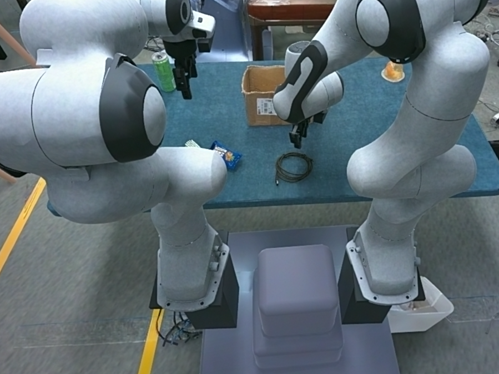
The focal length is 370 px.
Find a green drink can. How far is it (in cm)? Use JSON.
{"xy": [158, 59], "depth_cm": 132.9}
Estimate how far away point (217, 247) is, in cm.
92.2
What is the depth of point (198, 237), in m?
0.86
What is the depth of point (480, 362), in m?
1.51
